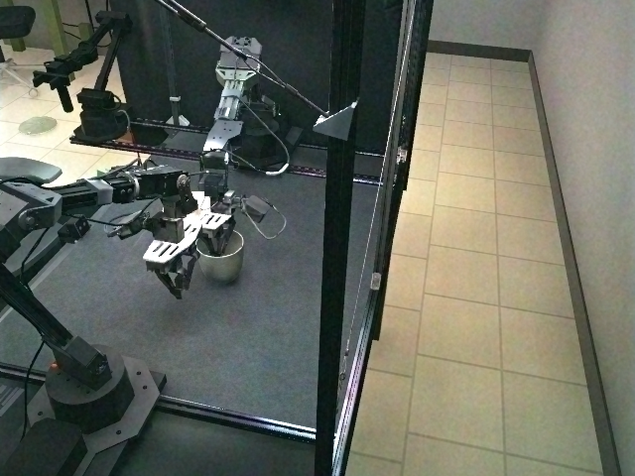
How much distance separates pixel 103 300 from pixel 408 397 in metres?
1.154

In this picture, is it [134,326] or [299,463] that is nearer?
[299,463]

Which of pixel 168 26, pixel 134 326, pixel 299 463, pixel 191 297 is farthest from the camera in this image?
pixel 168 26

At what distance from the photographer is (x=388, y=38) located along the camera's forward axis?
5.168 feet

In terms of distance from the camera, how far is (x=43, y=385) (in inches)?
39.43

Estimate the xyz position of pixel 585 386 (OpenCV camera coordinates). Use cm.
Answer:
(95.9, 53.0, 203.8)

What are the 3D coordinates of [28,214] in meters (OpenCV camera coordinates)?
(-0.341, -0.027, 0.672)

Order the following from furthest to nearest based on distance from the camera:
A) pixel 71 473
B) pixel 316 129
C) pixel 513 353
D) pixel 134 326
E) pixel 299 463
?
pixel 513 353 > pixel 134 326 > pixel 299 463 > pixel 71 473 > pixel 316 129

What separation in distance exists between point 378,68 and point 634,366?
3.798ft

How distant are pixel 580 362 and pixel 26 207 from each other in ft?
6.656

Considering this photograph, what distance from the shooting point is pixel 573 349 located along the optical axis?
2.176 metres

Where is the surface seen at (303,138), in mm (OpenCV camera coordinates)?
(-47, -325, 1855)

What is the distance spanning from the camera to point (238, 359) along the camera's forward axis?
111.6cm

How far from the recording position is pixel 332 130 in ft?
1.400

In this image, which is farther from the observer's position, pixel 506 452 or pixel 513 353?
pixel 513 353

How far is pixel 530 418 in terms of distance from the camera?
192.2 cm

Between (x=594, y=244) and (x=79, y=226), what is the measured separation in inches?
73.74

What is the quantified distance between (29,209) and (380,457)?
143.8cm

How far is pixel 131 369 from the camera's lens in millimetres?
1037

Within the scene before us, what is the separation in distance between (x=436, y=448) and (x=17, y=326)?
50.70 inches

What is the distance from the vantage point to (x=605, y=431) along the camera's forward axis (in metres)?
1.803

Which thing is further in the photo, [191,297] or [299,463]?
[191,297]

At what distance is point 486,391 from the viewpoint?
200.8 cm
